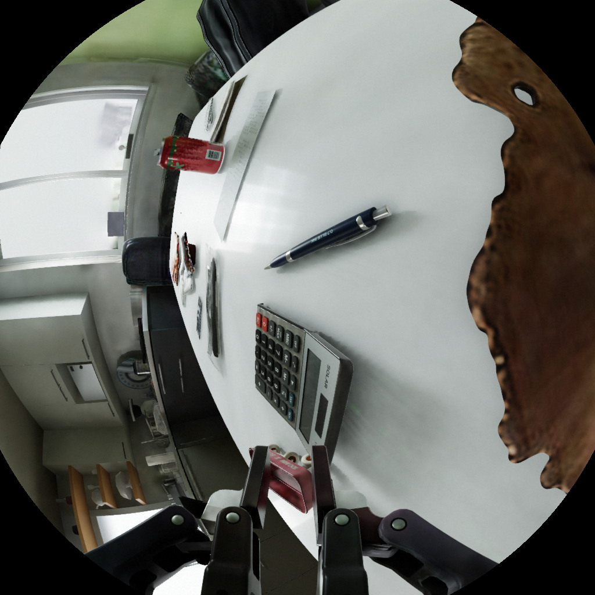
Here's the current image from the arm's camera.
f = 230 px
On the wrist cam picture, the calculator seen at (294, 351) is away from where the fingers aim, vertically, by 2.4 centimeters up.
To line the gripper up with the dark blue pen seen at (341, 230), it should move 3.2 centimeters to the right and 11.5 centimeters up.
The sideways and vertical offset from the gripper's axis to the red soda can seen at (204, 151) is 16.2 centimeters to the left and 30.2 centimeters up.
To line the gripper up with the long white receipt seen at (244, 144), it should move 7.6 centimeters to the left and 27.8 centimeters up.
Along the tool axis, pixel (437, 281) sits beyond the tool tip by 2.4 centimeters.
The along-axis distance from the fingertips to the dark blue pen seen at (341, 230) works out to 6.6 centimeters.
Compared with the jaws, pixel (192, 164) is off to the left.
